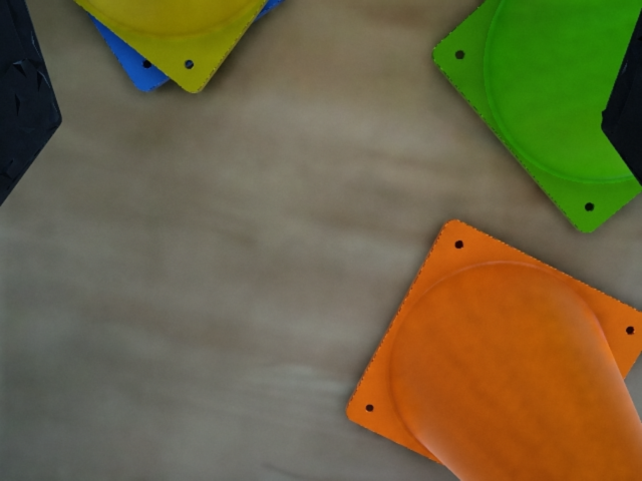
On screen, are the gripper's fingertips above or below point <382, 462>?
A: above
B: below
A
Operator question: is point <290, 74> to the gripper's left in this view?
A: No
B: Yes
B
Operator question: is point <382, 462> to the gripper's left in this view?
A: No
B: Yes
A
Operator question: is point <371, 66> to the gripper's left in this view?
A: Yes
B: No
B
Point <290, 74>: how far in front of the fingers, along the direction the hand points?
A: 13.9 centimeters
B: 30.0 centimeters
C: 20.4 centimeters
C
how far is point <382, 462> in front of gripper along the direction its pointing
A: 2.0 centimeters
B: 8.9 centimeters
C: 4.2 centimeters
B
